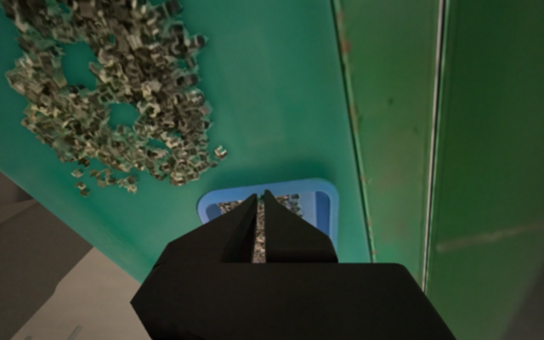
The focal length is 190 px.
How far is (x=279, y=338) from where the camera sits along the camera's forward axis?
0.04 meters

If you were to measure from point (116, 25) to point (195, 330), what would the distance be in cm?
15.0

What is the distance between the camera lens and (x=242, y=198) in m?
0.15

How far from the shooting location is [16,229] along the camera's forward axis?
0.36 meters

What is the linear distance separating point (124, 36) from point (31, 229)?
1.755 ft

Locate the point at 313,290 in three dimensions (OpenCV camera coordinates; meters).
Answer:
(0.010, 0.029, 0.046)

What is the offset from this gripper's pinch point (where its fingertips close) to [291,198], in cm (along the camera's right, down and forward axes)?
(2.5, 0.5, 3.5)

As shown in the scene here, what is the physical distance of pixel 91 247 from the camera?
1.584 ft

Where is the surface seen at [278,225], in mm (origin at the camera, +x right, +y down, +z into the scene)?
(2, 19, 63)

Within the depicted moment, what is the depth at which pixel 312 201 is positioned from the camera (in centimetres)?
17.3

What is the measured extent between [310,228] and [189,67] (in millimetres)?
119

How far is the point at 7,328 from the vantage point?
0.33 metres

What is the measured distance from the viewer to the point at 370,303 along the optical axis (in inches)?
1.65

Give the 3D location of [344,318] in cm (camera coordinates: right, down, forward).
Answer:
(1.6, 3.2, 4.0)

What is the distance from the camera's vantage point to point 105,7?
100mm

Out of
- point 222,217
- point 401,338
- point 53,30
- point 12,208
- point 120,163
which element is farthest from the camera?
point 12,208

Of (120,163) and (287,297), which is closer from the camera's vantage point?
(287,297)

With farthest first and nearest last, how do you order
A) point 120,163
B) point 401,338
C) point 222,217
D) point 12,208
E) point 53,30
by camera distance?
point 12,208, point 120,163, point 53,30, point 222,217, point 401,338

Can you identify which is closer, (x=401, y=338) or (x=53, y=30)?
(x=401, y=338)

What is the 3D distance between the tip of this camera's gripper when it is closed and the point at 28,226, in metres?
0.56

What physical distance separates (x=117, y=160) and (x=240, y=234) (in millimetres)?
134

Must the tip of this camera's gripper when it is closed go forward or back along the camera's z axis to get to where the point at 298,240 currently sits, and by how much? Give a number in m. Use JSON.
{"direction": "back", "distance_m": 0.078}

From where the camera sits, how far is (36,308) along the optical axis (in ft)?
1.21

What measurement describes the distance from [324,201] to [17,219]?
1.936ft

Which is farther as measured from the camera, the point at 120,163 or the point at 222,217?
the point at 120,163

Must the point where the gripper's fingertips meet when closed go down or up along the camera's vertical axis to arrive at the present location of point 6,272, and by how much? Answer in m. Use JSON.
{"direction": "down", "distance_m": 0.167}

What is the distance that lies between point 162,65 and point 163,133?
0.149 ft
